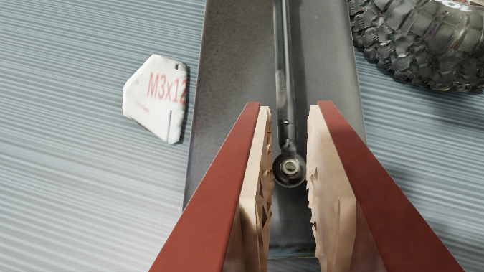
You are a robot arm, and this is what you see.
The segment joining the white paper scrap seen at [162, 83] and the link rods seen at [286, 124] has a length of 0.087 metres.
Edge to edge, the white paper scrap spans 0.032 metres.
